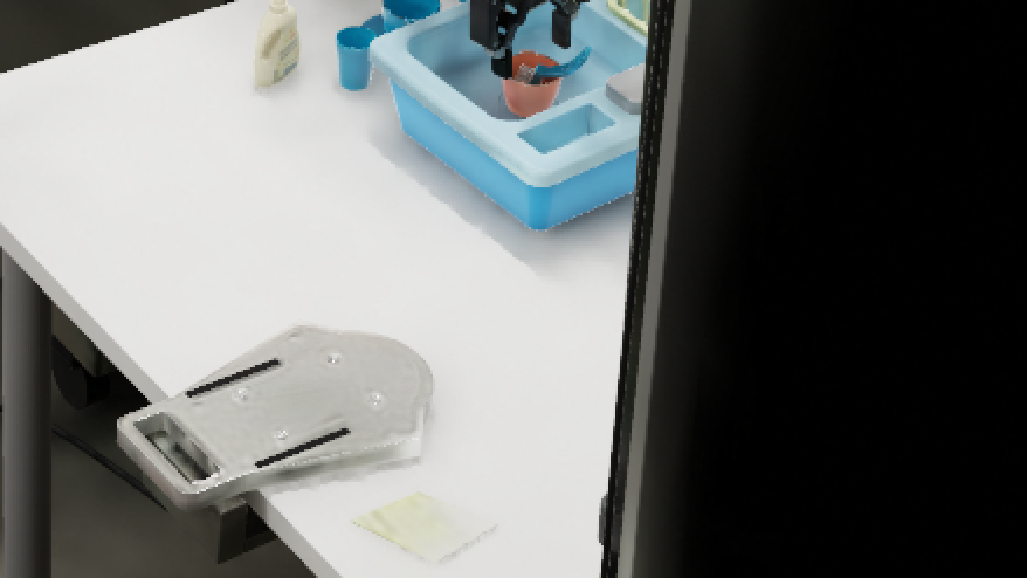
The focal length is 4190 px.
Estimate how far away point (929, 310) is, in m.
2.808
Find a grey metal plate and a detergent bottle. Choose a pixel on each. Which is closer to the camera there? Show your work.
Grey metal plate: at (246, 438), depth: about 364.0 cm
Detergent bottle: at (279, 47), depth: about 410.0 cm
Compare the depths: 364.0 < 410.0
Closer: grey metal plate
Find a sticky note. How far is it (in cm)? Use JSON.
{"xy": [394, 520], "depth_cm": 359.9}
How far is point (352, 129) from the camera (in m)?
4.076
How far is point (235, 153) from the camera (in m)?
4.022
